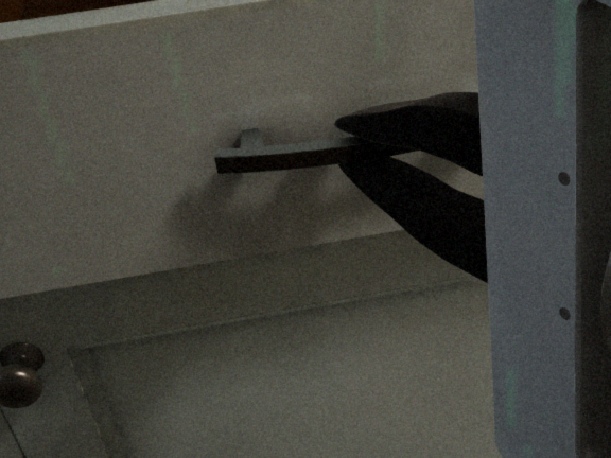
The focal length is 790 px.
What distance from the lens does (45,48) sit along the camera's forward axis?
12.31 inches

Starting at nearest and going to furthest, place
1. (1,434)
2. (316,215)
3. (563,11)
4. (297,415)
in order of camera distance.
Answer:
(563,11), (316,215), (1,434), (297,415)

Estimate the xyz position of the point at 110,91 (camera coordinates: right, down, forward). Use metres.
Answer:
(-0.080, -0.056, 0.326)

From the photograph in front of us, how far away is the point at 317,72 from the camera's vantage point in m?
0.334

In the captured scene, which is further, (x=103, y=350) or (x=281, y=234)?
(x=103, y=350)

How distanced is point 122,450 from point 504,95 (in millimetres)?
420

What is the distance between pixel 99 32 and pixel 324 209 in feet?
0.420

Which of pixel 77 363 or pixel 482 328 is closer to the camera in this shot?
pixel 77 363

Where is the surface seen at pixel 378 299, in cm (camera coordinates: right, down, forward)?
(4.7, 4.5, 50.7)

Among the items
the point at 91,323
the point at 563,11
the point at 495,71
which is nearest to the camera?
the point at 563,11

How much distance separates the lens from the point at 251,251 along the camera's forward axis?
1.252 feet

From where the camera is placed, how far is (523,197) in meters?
0.229

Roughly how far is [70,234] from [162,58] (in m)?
0.096

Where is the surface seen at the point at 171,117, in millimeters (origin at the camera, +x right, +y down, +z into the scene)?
(-57, -47, 336)

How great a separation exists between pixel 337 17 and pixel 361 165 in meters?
0.061

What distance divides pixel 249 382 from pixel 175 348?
59 millimetres

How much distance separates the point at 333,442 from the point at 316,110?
31.4 centimetres

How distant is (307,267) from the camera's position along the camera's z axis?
47.3cm

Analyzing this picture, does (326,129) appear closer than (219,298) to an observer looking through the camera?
Yes

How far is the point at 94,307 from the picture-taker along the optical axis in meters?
0.469

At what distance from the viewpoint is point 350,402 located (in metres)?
0.557

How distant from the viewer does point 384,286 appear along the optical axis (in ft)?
1.605

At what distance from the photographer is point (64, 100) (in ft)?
1.069
